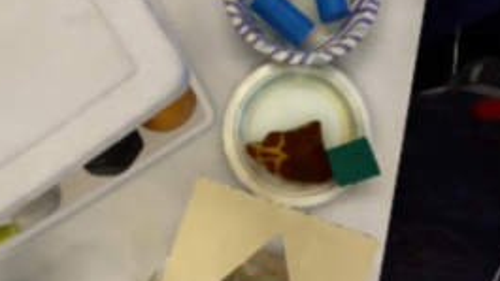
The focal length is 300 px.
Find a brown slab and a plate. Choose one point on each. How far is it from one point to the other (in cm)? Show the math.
Brown slab: pixel (291, 146), depth ≈ 30.0 cm
Plate: pixel (253, 104), depth ≈ 30.9 cm
Difference across the image ≈ 5.8 cm
Depth difference = 30.9 - 30.0 = 0.9 cm
Straight-line distance = √(difference across the image² + depth difference²) = √(5.8² + 0.9²) = 5.9 cm
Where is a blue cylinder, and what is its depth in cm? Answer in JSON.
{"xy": [291, 27], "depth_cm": 28.3}
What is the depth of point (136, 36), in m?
0.177
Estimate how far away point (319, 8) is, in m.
0.292
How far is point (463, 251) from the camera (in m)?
1.104
